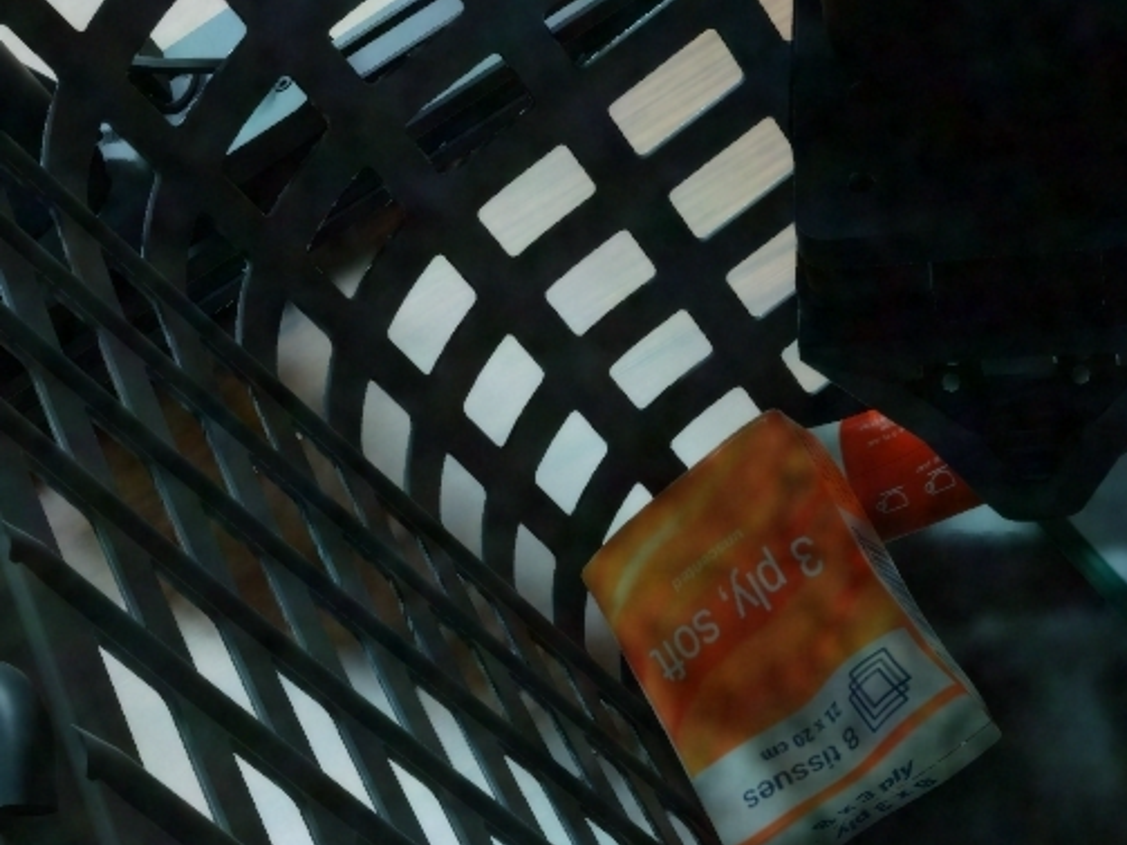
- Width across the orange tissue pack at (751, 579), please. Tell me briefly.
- Maybe 53 mm.
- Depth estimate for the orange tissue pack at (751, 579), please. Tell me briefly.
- Approximately 475 mm.
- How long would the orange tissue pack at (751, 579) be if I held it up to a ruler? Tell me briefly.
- It comes to about 76 mm.
